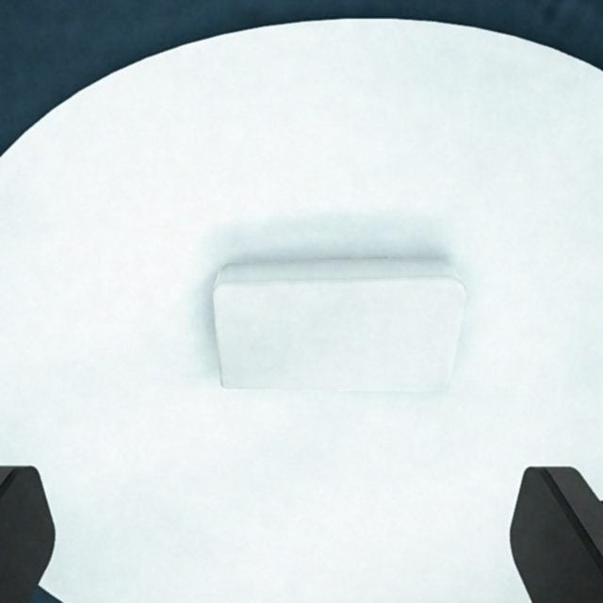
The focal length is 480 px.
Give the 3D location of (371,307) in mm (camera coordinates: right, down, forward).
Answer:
(15, 1, 107)

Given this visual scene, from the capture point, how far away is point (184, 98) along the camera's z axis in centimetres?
8.6

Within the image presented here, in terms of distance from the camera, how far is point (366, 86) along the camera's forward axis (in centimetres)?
8.6

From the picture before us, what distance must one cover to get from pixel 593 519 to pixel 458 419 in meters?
0.069

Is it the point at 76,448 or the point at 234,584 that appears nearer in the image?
the point at 76,448

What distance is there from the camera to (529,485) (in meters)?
0.083

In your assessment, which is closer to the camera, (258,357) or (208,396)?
(258,357)

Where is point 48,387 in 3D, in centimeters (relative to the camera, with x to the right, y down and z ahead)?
(-6.6, 2.3, 12.7)

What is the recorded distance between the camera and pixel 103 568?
0.156 meters

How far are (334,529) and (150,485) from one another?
0.062m

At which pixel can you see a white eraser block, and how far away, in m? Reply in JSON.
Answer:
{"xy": [356, 334], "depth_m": 0.110}

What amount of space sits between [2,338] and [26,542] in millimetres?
52

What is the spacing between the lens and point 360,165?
9.9cm

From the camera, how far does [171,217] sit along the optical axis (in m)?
0.106

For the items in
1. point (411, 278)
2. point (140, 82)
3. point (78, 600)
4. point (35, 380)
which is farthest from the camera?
point (78, 600)

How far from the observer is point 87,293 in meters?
0.114

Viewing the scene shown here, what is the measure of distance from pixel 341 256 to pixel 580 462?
0.096 metres

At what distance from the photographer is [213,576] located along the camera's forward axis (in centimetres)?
16.7
